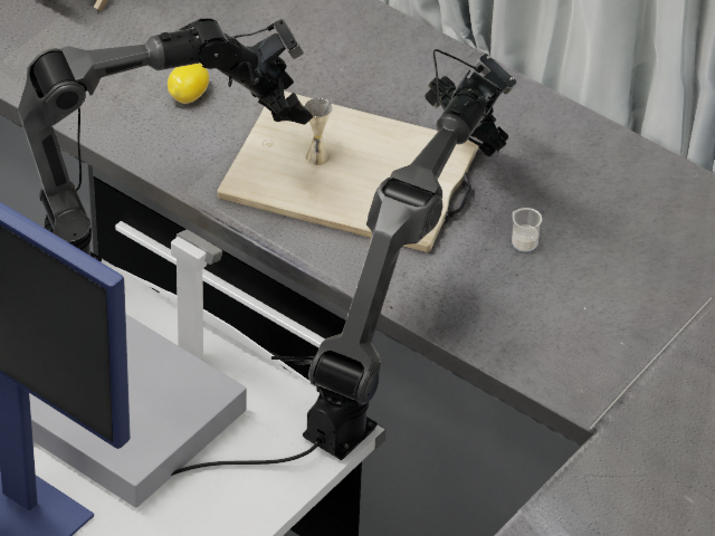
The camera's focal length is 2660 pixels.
how far the clear glass beaker near column 521, row 239 from the silver metal jigger near column 317, row 149
Answer in feet.
1.3 feet
Let me know the depth of the clear glass beaker near column 521, row 239. Answer in feet.
14.4 feet
Seen from the camera, which is farther off, the point at column 19, row 287 or the silver metal jigger near column 317, row 149?
the silver metal jigger near column 317, row 149
Looking at this photo, what's the depth of the point at column 677, row 393, in feet?
13.8 feet
Depth to the point at column 397, row 99, please. Answer in feet.
15.3 feet
